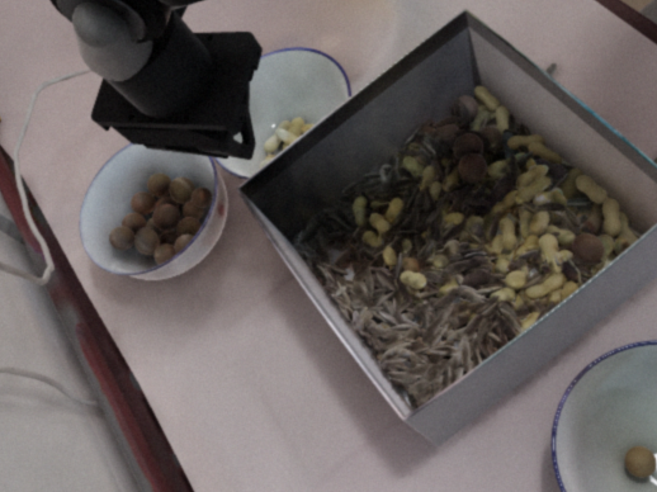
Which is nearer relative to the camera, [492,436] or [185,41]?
[185,41]

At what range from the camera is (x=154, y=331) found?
647 mm

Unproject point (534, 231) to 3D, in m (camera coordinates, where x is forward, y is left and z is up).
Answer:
(0.527, -0.156, 0.011)

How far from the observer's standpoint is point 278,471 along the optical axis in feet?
1.82

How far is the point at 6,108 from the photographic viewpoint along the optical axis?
844mm

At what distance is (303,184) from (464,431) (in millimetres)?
234

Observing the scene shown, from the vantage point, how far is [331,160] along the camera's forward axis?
57.9 cm

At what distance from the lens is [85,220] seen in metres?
0.64

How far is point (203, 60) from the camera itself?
0.42 metres

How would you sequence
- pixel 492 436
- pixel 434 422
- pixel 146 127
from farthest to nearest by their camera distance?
pixel 492 436
pixel 434 422
pixel 146 127

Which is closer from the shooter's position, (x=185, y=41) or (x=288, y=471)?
(x=185, y=41)

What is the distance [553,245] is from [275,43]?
387 mm

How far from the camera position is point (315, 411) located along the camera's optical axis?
1.856 ft

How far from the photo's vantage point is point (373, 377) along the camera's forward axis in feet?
1.47

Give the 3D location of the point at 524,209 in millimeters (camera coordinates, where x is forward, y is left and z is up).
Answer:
(534, -151, 28)

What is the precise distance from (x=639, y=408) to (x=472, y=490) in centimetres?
13.0

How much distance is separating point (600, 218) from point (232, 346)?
1.055 feet

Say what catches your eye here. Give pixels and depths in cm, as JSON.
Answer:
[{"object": "white cable", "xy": [18, 273], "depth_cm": 42.4}, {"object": "brown ball", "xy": [636, 462], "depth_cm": 45.2}, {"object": "dark reddish-brown ball", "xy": [478, 168], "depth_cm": 55.5}]
